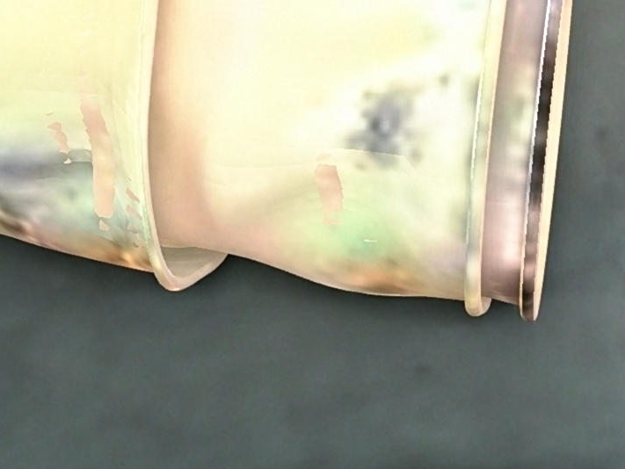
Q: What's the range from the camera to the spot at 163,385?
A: 318 mm
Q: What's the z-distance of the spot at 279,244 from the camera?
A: 283 mm
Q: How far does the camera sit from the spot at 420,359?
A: 318 mm
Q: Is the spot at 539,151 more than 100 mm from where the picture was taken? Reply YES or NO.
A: YES
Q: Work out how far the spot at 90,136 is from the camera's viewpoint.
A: 279 mm
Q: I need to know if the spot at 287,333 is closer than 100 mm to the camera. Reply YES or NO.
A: NO
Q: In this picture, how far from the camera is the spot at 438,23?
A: 263 mm
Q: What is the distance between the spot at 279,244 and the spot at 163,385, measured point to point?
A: 51 mm
